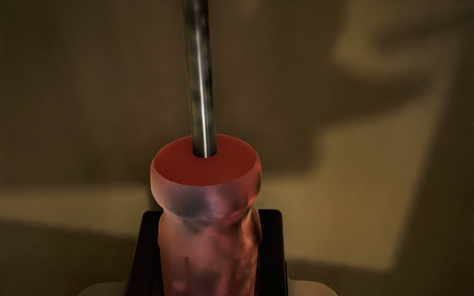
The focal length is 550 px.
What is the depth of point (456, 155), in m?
0.183
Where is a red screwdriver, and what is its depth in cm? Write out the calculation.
Position in the image: (206, 180)
Endpoints: (162, 148), (252, 148)
Size in the image = 252 - 162 = 90 px
Physical size ~ 2.3 cm
Depth = focal length * physical size / size in the image = 550 * 2.3 / 90 = 14.1 cm
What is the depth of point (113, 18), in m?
0.165
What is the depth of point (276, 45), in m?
0.169
